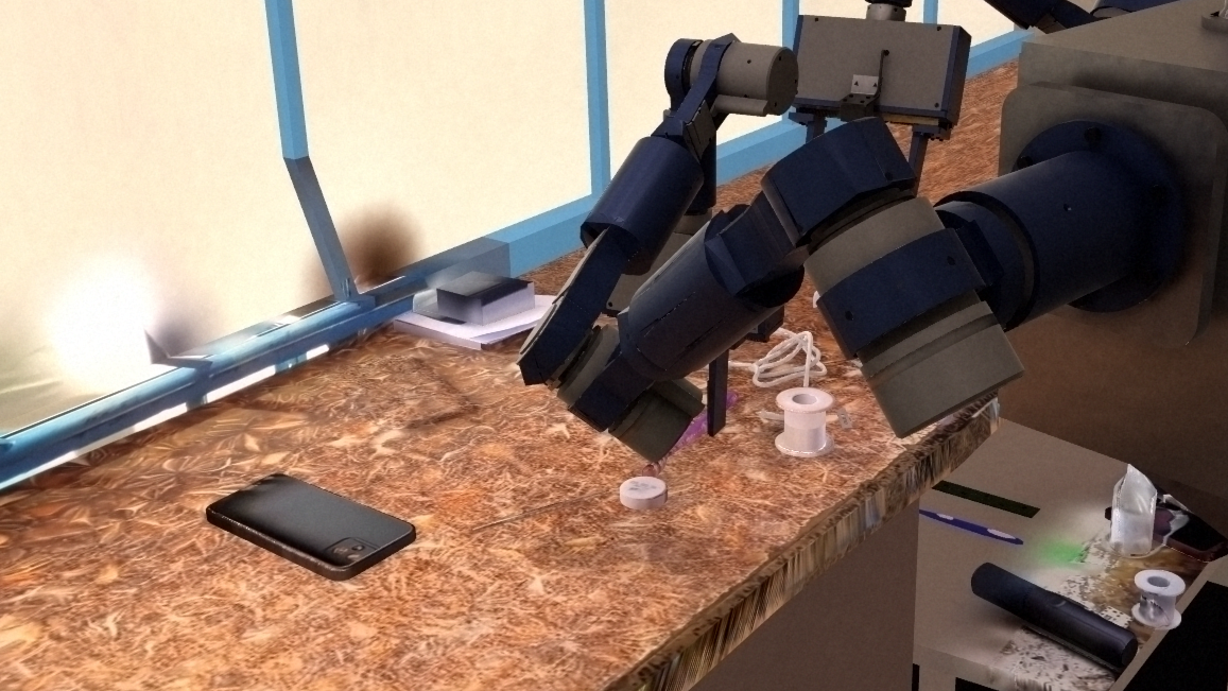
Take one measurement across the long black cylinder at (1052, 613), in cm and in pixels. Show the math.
Actual size ≈ 19.3 cm
Edges: (973, 574), (1135, 655)
Size in pixels = sqrt((1135 - 973)^2 + (655 - 574)^2) = 181 px
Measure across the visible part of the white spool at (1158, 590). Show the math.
Actual size ≈ 6.5 cm
Edges: (1155, 629), (1161, 570)
Size in pixels = sqrt((1161 - 1155)^2 + (629 - 570)^2) = 59 px
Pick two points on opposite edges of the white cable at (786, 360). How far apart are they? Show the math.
Actual size ≈ 6.7 cm
Edges: (753, 382), (812, 344)
Size in pixels = sqrt((812 - 753)^2 + (382 - 344)^2) = 70 px
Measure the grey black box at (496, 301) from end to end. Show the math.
Actual size ≈ 10.7 cm
Edges: (436, 291), (533, 308)
Size in pixels = sqrt((533 - 436)^2 + (308 - 291)^2) = 98 px
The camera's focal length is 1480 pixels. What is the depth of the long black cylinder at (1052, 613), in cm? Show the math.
Depth = focal length * actual size / size in pixels = 1480 * 19.3 / 181 = 157.8 cm
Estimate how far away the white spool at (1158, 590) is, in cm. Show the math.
Depth = focal length * actual size / size in pixels = 1480 * 6.5 / 59 = 163.1 cm
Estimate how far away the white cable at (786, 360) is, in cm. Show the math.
Depth = focal length * actual size / size in pixels = 1480 * 6.7 / 70 = 141.7 cm
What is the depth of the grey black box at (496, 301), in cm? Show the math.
Depth = focal length * actual size / size in pixels = 1480 * 10.7 / 98 = 161.6 cm
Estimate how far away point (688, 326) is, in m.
0.885
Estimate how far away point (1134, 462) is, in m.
0.963
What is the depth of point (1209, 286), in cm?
85.8
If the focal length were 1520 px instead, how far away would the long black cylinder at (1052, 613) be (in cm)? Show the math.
Depth = focal length * actual size / size in pixels = 1520 * 19.3 / 181 = 162.1 cm
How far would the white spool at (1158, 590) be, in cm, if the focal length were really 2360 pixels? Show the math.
Depth = focal length * actual size / size in pixels = 2360 * 6.5 / 59 = 260.0 cm
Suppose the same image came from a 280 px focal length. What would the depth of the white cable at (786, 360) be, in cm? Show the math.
Depth = focal length * actual size / size in pixels = 280 * 6.7 / 70 = 26.8 cm
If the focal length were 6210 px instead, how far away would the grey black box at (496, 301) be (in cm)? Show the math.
Depth = focal length * actual size / size in pixels = 6210 * 10.7 / 98 = 678.0 cm
